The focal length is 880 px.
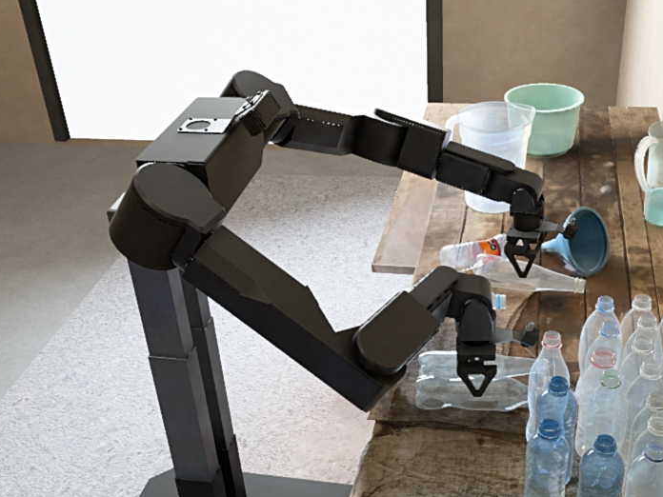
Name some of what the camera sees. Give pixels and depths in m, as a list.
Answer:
- blue plastic bottle (599,467): 1.195 m

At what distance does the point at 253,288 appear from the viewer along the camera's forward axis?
4.020 feet

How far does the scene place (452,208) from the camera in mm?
2252

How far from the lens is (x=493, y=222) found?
217.1 centimetres

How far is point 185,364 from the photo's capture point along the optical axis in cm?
158.9

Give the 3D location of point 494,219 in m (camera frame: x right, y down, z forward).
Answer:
(0.406, -0.072, 2.183)

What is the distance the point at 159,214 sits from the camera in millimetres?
1202

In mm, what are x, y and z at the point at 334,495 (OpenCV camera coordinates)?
(8, 610, 2148)

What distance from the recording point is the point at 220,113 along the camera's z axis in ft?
4.784

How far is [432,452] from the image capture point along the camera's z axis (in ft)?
4.878

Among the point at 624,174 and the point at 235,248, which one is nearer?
the point at 235,248

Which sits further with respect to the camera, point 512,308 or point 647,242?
point 647,242

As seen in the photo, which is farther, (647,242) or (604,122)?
(604,122)

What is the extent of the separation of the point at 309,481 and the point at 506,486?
883mm

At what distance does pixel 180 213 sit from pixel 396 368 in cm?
36.8

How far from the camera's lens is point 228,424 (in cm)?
181.2

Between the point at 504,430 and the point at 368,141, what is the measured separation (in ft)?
2.158

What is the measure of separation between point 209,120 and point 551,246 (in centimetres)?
92.3
